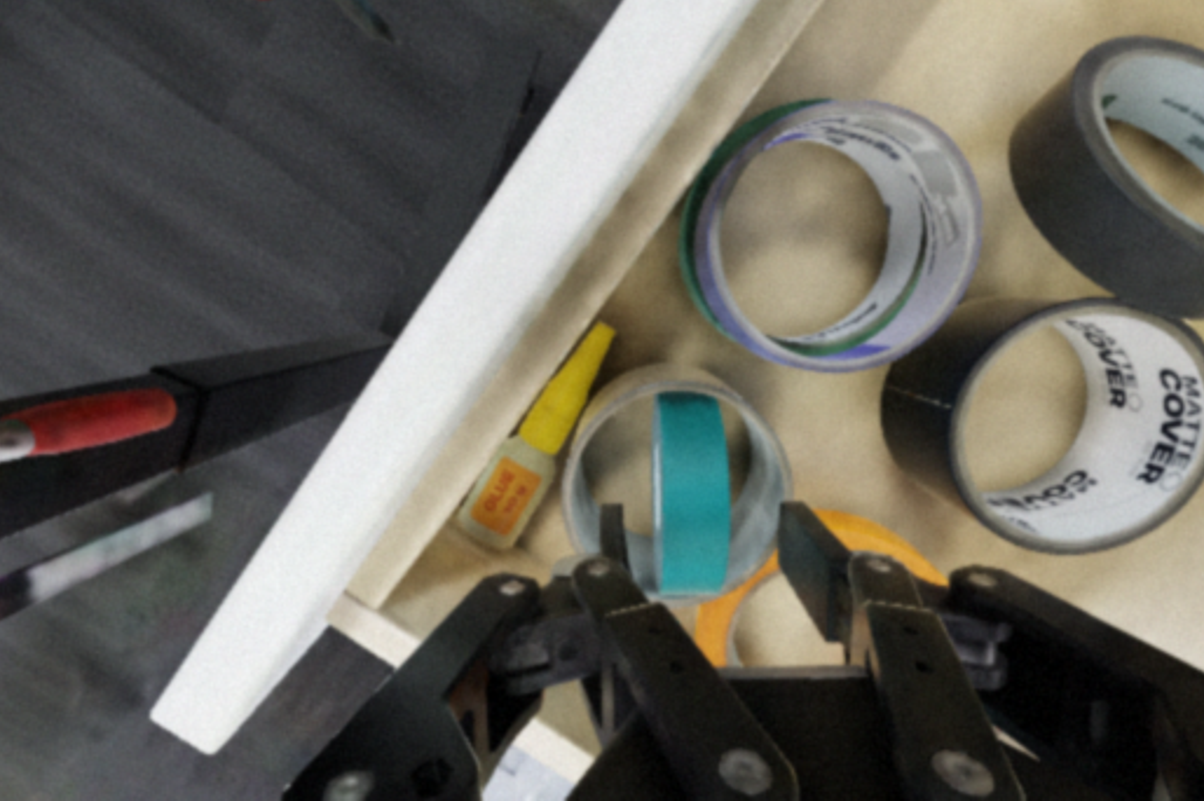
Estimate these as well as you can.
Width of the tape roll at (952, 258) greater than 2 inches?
yes

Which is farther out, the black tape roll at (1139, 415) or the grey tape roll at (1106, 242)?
The black tape roll, it's more distant.

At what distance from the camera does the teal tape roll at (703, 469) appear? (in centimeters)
Somewhere near 15.8 centimeters.

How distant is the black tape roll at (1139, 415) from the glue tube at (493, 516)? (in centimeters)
approx 24.8 centimeters

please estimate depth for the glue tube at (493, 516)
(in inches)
It's about 8.6 inches away.

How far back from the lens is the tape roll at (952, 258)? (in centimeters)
The tape roll at (952, 258) sits about 17.0 centimeters away.

